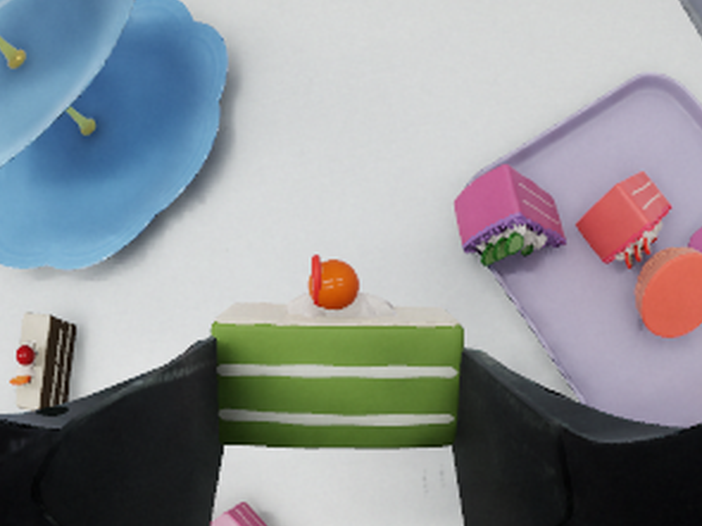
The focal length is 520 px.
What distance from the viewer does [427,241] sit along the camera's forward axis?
0.326 meters

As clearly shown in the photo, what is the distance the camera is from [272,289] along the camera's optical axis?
1.074 feet

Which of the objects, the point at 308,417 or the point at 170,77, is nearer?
the point at 308,417

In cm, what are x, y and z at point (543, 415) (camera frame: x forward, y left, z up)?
(7.9, -3.2, -2.5)

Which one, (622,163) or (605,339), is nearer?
(605,339)

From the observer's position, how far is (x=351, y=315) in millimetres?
134

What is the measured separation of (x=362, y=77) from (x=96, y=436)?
0.349 metres

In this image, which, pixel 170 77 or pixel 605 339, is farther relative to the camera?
pixel 170 77

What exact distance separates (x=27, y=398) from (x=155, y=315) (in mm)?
107

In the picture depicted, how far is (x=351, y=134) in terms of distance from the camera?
0.355 meters

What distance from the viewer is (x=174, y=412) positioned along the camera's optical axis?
0.312ft

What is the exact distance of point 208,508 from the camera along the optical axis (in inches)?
4.57

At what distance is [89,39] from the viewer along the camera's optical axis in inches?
11.00

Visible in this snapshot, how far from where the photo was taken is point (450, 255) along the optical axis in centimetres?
32.2

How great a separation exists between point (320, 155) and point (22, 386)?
260mm

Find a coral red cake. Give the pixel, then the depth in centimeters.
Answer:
(641,213), 26.5 centimeters

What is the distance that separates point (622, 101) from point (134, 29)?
415 mm

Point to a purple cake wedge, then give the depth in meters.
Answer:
(484, 208), 0.278 meters

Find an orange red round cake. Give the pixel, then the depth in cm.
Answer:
(691, 286), 25.9 cm

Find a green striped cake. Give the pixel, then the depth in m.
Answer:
(272, 353), 0.126 m

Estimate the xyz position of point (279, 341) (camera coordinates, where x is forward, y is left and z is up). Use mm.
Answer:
(126, 18, -19)
